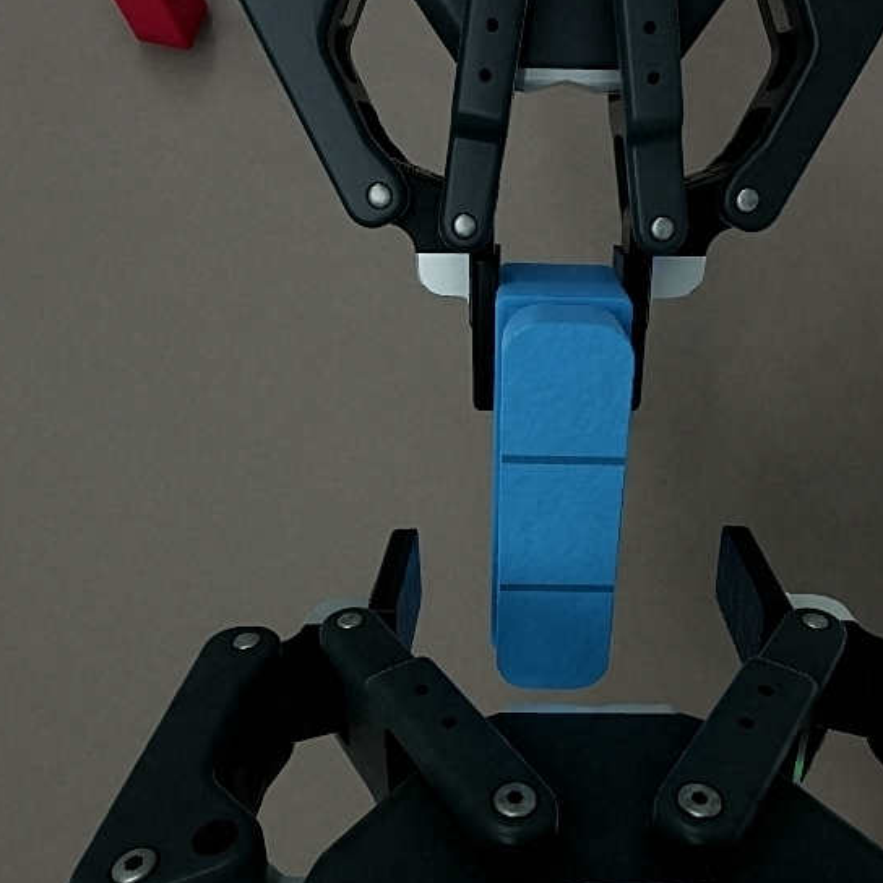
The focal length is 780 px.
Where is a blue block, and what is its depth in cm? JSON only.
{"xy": [577, 367], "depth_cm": 15.4}
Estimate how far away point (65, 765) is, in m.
0.314
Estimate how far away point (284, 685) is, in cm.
14.4
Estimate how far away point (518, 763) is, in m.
0.113
